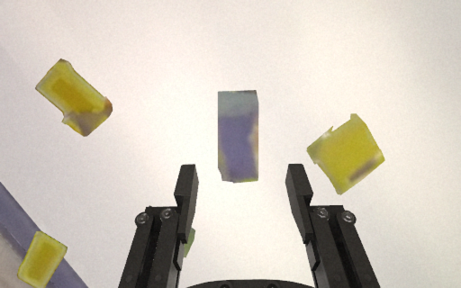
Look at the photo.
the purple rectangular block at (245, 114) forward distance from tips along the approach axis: 3.6 cm
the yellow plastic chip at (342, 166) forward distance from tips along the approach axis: 1.8 cm
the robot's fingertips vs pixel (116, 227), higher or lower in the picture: Higher
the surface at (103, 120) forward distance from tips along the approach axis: 3.4 cm
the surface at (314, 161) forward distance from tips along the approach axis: 1.9 cm
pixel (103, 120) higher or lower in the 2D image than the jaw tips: Higher
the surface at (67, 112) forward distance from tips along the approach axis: 3.6 cm
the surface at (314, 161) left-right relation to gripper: Right
